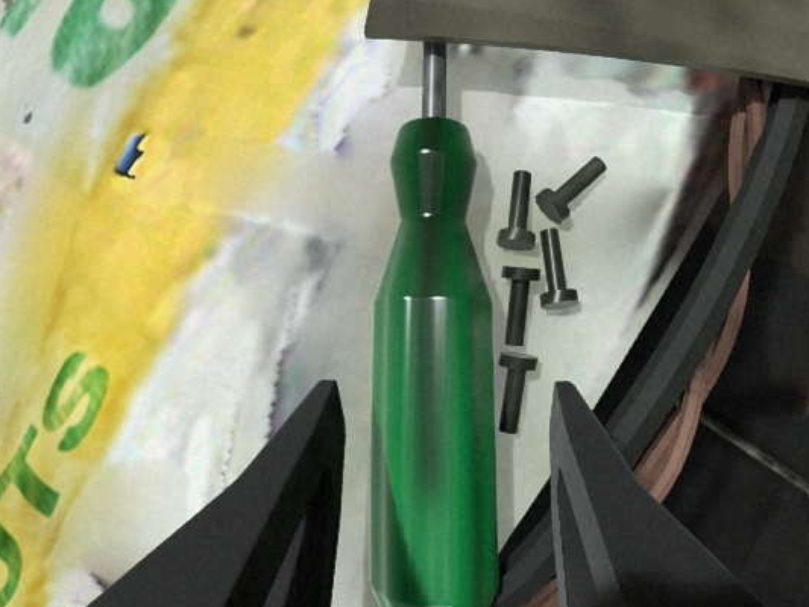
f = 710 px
In this picture, how far from the camera is the grey flat file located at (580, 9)?

The depth is 13.2cm.

How much lateral travel brings the tool tip in line with the grey flat file?

That's 2.6cm right.

